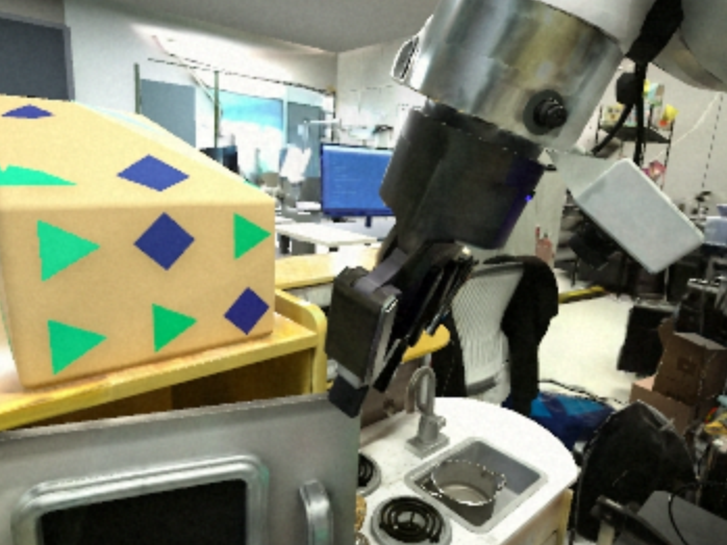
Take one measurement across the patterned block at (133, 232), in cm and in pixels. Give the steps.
Actual span ≈ 19.1 cm
Opposite edges: (118, 110), (149, 363)
Apparent span = √((149 - 118)² + (363 - 110)²) = 255 px
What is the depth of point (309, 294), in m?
0.68
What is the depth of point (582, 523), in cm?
148.0
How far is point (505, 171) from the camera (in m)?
0.20
